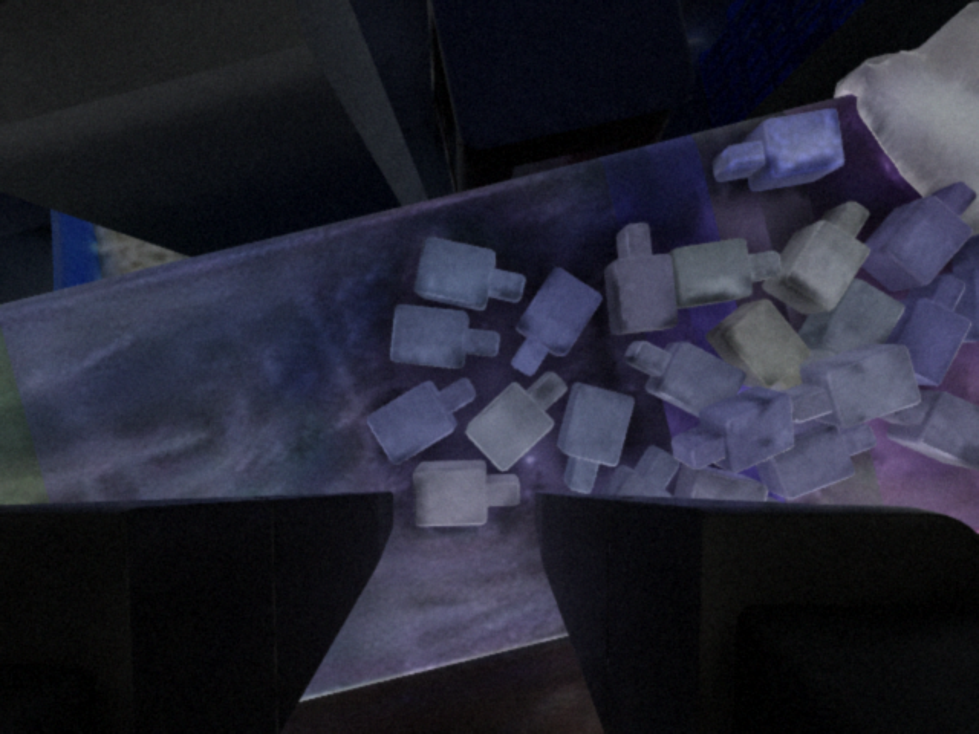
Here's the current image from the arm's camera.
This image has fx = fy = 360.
the spot at pixel x=907, y=94 relative to gripper (millimeters; positive means right and down and forward): [+133, -122, +7]
the spot at pixel x=585, y=713 ahead of fingertips along the gripper's pointing direction (millimeters): 37
wrist-cam end effector alignment to the spot at pixel x=585, y=713 (millimeters; positive means right and down): [+46, +102]
wrist-cam end effector alignment to the spot at pixel x=953, y=165 (millimeters; count right and down as positive): [+146, -100]
remaining stroke from the fingertips to the spot at pixel x=953, y=165 (millimeters): 6
